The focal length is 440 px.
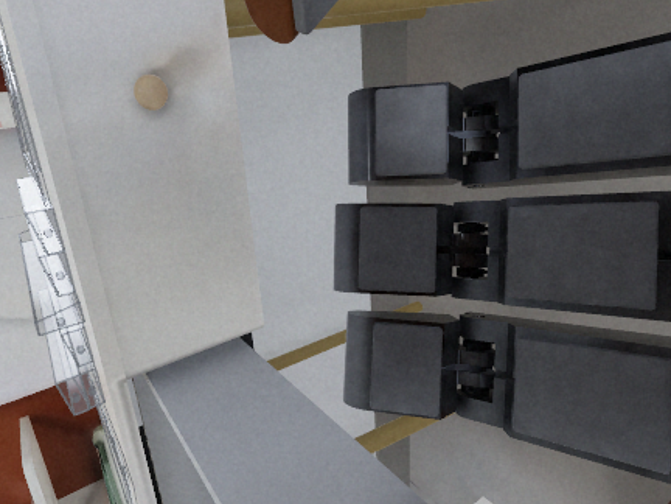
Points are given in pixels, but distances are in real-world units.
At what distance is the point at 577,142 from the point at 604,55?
22mm

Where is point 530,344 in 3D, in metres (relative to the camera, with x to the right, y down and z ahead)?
(0.051, 0.025, 0.126)

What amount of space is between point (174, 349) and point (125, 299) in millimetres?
57

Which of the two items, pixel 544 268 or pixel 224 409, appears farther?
pixel 224 409

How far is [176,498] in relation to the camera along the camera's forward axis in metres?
0.473

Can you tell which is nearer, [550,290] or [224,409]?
[550,290]

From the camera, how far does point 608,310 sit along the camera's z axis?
0.122 meters

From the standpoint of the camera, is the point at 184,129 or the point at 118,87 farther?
the point at 184,129

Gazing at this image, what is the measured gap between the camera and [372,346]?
0.450 feet

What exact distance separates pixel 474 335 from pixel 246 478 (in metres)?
0.164

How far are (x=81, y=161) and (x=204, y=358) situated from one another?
0.179 meters

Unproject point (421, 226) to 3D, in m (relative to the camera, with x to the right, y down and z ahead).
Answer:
(0.025, -0.008, 0.137)

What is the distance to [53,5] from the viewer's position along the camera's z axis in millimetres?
224

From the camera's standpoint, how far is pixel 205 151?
299 mm

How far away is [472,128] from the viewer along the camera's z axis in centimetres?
14.3

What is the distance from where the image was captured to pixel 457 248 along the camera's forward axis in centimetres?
14.7

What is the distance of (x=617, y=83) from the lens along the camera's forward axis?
117 millimetres
